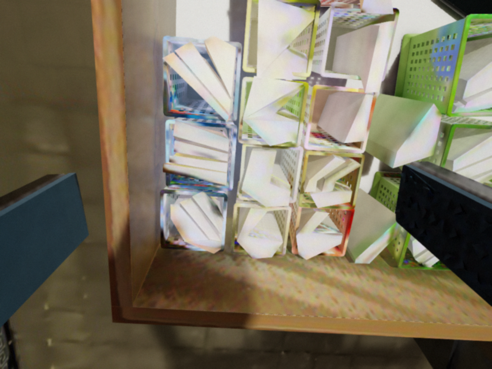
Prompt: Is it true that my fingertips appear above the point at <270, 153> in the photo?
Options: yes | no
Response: no

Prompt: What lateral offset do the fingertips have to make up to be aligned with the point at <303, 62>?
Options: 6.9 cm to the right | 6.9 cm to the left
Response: 6.9 cm to the right

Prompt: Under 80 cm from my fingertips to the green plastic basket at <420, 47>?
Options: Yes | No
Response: Yes

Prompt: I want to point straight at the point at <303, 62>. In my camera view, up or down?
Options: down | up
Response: up

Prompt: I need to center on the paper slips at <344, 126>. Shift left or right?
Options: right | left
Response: right

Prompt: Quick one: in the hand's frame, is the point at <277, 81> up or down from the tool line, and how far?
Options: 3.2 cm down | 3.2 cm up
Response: 3.2 cm up

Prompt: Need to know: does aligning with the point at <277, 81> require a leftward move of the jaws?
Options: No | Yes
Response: No

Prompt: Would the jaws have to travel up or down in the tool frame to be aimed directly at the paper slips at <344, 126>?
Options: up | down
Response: down

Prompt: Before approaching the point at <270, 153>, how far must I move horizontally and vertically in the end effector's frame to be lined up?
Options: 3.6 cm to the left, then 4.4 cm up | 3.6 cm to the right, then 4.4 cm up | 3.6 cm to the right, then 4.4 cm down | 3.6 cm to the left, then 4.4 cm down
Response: 3.6 cm to the right, then 4.4 cm down

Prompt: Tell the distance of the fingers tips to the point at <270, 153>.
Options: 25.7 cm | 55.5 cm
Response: 25.7 cm

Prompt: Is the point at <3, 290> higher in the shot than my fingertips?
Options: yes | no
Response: no

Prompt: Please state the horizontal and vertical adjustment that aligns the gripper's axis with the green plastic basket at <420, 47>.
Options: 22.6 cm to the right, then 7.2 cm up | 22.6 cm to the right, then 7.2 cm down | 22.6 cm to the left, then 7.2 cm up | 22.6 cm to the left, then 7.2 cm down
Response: 22.6 cm to the right, then 7.2 cm up

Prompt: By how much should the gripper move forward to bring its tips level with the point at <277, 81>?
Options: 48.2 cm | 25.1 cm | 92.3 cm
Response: 25.1 cm

